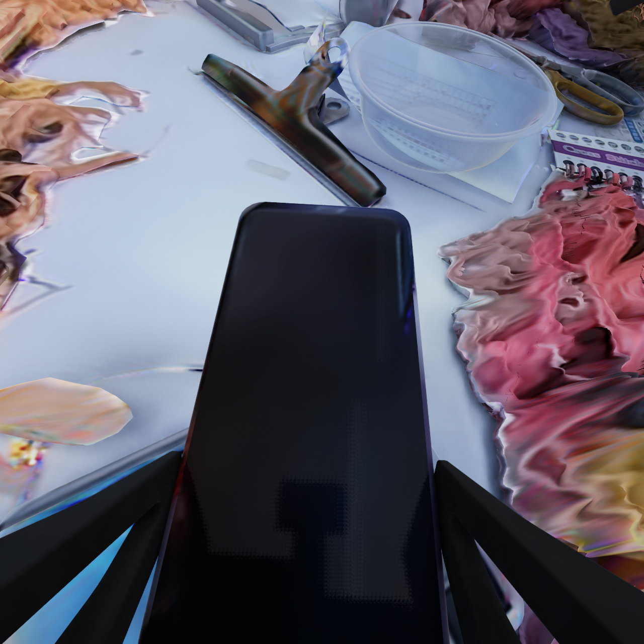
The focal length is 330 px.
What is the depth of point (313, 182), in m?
0.32
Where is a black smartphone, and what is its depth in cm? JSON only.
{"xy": [297, 482], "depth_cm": 10.2}
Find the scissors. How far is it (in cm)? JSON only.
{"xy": [599, 101], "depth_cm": 38.9}
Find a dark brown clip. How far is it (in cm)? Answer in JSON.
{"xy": [284, 109], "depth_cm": 34.4}
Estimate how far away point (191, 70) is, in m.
0.42
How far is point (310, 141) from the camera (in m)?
0.33
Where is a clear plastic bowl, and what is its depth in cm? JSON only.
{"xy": [451, 125], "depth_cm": 36.8}
